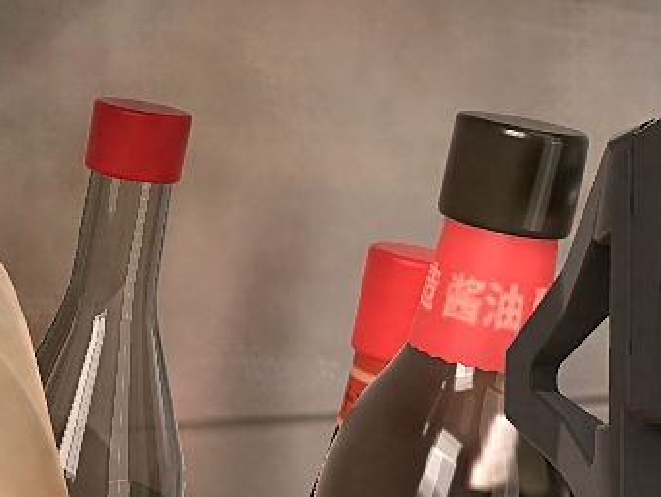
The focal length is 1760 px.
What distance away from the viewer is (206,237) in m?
0.601

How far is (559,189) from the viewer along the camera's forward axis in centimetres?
40.3

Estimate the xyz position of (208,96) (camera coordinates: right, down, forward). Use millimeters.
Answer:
(-41, -51, 586)

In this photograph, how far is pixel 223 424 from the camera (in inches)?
24.74

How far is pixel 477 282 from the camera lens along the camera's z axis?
0.406 m

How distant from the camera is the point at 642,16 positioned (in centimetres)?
72.7

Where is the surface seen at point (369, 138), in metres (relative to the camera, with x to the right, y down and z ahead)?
(0.014, -0.040, 0.641)

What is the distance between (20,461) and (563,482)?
0.136 m

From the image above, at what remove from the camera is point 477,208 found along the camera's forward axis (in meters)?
0.403

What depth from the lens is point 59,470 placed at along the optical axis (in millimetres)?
357

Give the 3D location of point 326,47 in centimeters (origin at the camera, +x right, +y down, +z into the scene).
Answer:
(-0.1, -7.0, 61.6)

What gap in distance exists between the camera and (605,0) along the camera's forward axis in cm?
70.9

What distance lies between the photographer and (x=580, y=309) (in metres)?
0.307
